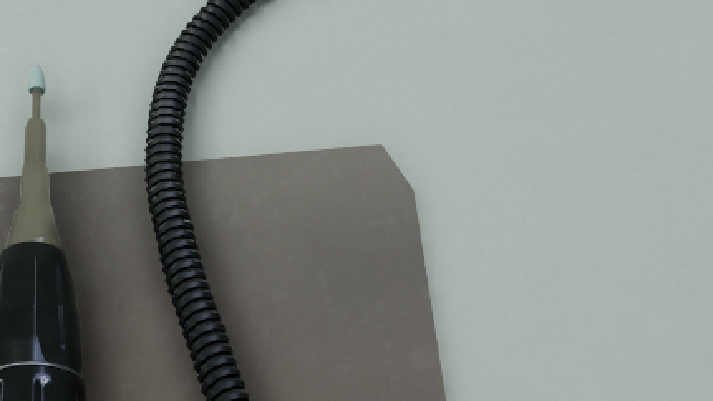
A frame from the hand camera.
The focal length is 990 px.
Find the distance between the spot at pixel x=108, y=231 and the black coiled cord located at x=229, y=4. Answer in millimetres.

84 millimetres

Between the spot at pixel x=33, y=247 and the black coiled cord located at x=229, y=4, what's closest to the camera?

the spot at pixel x=33, y=247

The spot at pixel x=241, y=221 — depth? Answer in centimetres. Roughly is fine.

27 centimetres

